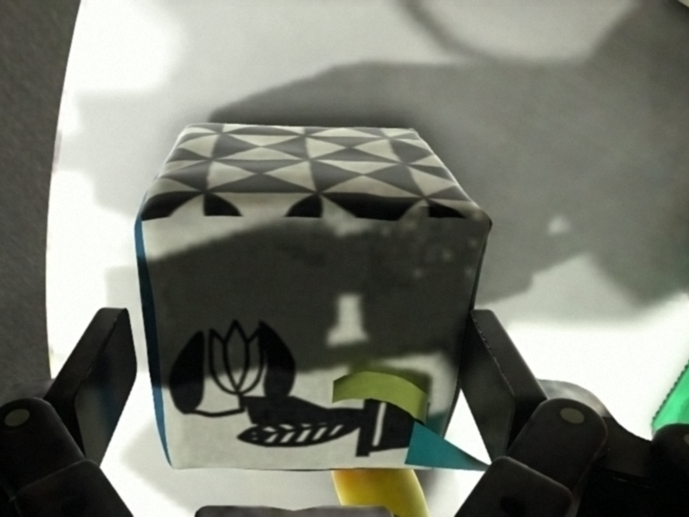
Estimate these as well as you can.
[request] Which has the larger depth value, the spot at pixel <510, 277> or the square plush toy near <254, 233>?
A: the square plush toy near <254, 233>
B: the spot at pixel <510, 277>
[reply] B
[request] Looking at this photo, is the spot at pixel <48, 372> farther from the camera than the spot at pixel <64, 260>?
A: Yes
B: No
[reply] A
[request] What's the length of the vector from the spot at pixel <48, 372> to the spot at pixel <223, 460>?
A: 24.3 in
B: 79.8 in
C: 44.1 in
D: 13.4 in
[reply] C
